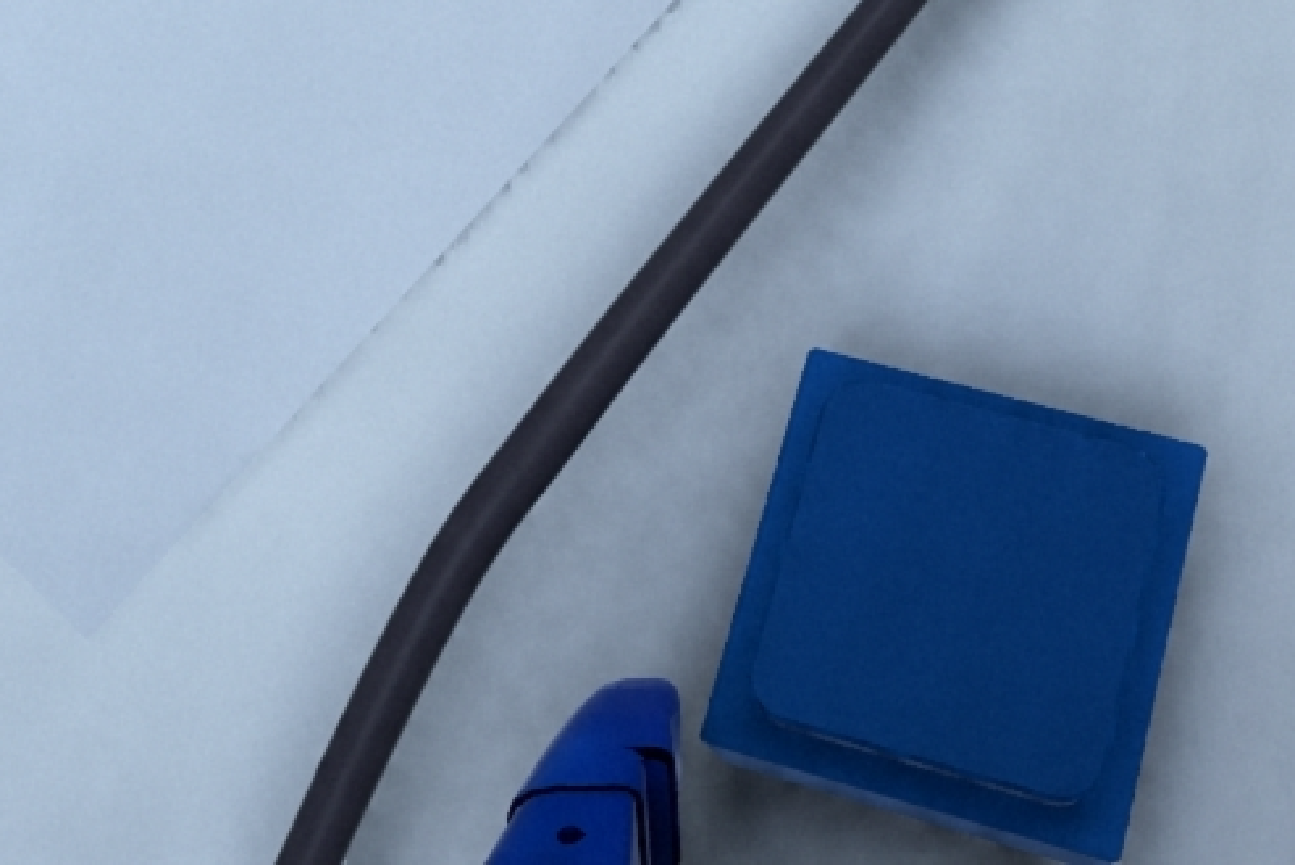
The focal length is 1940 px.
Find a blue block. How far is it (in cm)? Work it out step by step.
Position in the image: (939, 661)
Edge pixels: (905, 814), (1011, 397)
Apparent size = sqrt((1011 - 905)**2 + (814 - 397)**2) = 430 px
Real size ~ 3.2 cm
Distance from the camera = focal length * real size / apparent size = 1940 * 3.2 / 430 = 14.4 cm
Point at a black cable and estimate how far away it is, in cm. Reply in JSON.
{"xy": [516, 495], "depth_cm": 13.8}
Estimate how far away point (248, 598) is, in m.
0.171
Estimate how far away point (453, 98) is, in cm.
18.5
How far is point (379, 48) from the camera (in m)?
0.188
